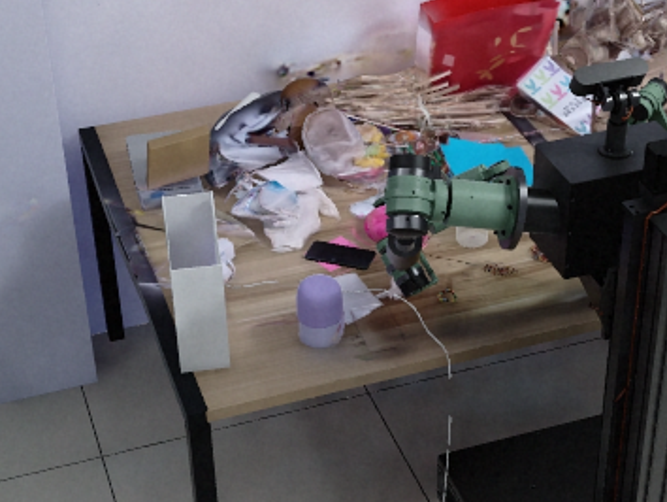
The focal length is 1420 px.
### Quick check: how far is the white plastic bags at (283, 202) from the red bag at (492, 23)? Report lengths in cm. Answer in JSON.
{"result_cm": 83}

### checking depth order, the cardboard carton at (164, 153) or the white paper bag at (200, 291) nearer the camera? Answer in JSON.
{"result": "white paper bag"}

### What distance is the red bag at (492, 23) from the camera at? Report lengths in cm. Answer in JSON.
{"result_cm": 391}

### So how far away from us is the white plastic bags at (283, 202) in this picture? Report lengths in cm. Answer in JSON.
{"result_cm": 357}

